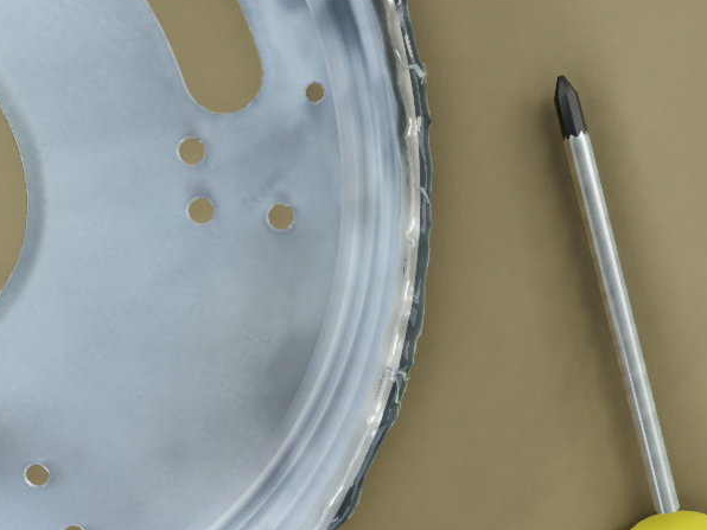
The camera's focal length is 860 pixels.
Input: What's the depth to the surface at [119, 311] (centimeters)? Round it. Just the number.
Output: 19
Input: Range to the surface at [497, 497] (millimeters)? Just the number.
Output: 192
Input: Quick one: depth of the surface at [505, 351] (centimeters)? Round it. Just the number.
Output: 19
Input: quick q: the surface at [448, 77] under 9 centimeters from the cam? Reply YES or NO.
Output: NO
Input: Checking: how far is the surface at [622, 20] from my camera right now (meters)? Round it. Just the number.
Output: 0.17
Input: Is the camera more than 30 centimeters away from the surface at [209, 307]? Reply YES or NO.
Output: NO
